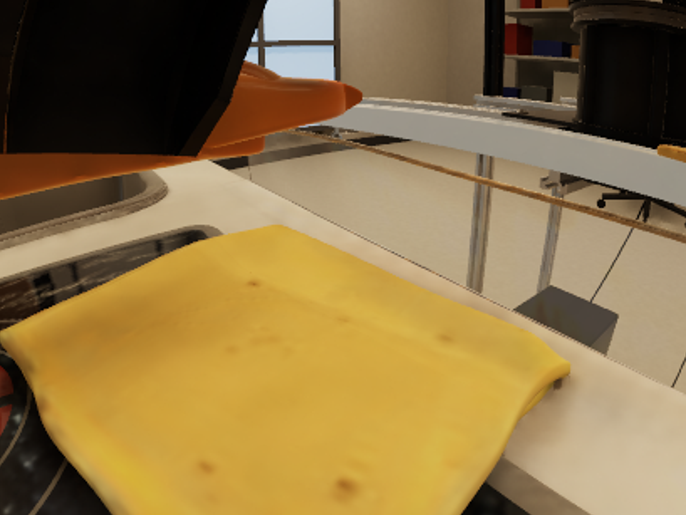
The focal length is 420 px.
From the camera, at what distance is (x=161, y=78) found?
38mm

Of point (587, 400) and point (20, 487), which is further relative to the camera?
point (587, 400)

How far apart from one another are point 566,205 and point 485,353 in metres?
0.039

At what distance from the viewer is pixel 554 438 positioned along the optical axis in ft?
0.214

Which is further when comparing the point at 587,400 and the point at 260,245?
the point at 260,245

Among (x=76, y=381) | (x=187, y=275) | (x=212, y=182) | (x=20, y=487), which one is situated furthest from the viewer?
(x=212, y=182)

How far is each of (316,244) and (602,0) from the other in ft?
0.641

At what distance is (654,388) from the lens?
0.233ft

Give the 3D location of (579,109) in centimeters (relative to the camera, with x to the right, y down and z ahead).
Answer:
(14.2, -8.9, 21.4)

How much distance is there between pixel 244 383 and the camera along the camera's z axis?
72mm

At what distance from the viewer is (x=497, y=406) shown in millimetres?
65

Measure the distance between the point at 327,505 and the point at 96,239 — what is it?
0.165 meters

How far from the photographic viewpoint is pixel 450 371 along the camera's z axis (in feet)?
0.240

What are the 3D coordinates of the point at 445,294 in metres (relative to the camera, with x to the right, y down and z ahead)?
(0.029, 0.011, 0.116)

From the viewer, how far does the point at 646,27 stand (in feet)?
0.493

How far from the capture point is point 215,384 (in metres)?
0.072

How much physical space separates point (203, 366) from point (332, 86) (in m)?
0.056
